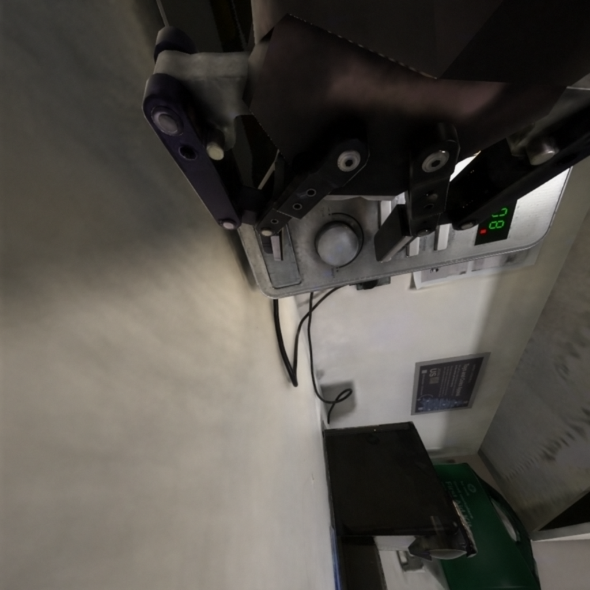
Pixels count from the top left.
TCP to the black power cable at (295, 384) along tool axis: 0.152 metres
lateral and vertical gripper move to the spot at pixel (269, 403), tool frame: 0.048 metres left, 0.121 metres down
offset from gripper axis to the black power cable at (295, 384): 0.021 metres left, 0.116 metres down
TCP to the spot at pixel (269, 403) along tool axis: 0.073 metres
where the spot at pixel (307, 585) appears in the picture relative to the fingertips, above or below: below
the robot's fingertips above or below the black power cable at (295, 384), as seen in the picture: above
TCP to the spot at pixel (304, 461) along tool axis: 0.201 metres
